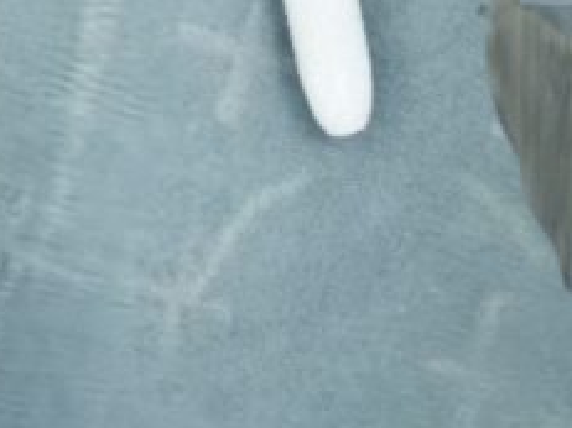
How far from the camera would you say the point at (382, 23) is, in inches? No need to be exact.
10
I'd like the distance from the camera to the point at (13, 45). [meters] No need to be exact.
0.25
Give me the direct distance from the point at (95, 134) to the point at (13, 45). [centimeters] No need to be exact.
2
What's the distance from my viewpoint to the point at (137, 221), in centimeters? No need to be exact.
26
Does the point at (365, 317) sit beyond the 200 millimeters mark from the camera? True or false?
True.
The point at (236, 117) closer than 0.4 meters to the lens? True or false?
True.
